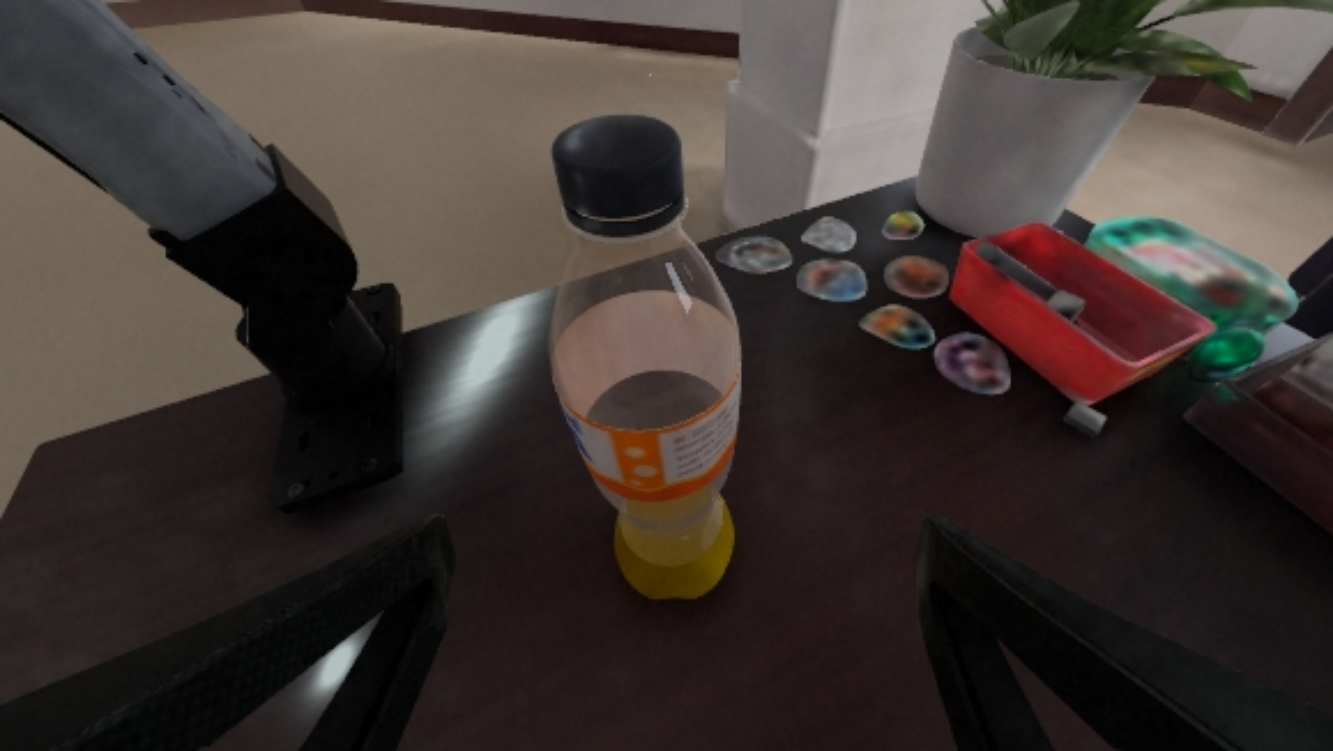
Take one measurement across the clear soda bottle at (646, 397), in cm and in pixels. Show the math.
Physical size ≈ 5.5 cm
Endpoints: (561, 406), (741, 388)
Apparent size = sqrt((741 - 561)^2 + (406 - 388)^2) = 181 px
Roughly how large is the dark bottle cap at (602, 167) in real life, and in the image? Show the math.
Physical size ≈ 2.7 cm
Endpoints: (555, 167), (683, 167)
Apparent size = 683 - 555 = 128 px
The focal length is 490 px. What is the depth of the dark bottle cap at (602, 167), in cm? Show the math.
Distance = focal length * physical size / apparent size = 490 * 2.7 / 128 = 10.3 cm
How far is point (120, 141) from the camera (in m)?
0.212
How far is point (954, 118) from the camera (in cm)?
43.5
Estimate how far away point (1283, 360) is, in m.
0.322
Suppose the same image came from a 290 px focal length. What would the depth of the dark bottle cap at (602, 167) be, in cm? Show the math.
Distance = focal length * physical size / apparent size = 290 * 2.7 / 128 = 6.1 cm
